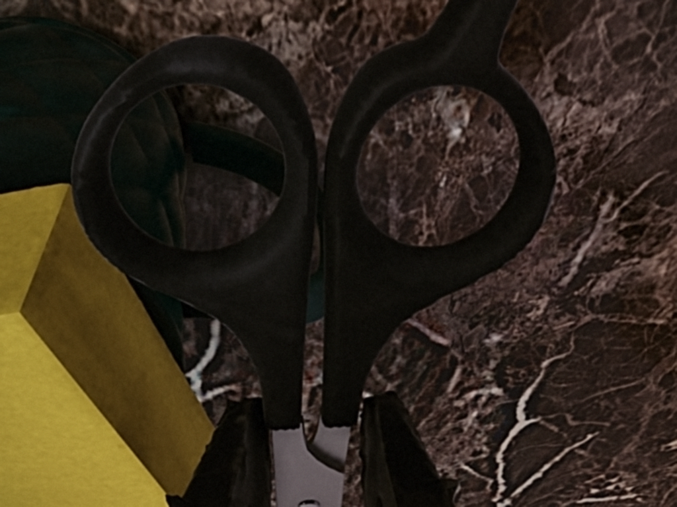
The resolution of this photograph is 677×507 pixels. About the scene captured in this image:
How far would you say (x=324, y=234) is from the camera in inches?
2.91

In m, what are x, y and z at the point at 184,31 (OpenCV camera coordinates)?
(-0.042, -0.060, 0.168)

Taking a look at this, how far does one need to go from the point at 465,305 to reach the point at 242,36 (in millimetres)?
143

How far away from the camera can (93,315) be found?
94 mm

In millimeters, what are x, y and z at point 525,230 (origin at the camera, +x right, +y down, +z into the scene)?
(22, -3, 74)

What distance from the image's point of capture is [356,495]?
1.228ft

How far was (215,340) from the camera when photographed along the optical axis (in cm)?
26.1

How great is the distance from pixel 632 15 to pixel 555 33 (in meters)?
0.021

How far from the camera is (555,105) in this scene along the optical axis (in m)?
0.193

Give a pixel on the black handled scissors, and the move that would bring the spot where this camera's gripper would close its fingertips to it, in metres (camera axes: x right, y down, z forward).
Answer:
(461, 45), offset (0.016, -0.048, -0.044)

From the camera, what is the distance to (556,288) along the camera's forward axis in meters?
0.254

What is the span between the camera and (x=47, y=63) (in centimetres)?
14.0

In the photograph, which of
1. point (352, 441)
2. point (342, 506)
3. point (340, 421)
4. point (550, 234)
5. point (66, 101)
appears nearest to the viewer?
point (340, 421)

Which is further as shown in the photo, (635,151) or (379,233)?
(635,151)

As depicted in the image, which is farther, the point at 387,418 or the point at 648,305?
the point at 648,305

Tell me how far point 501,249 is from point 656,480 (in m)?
0.390

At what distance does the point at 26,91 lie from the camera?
0.422ft
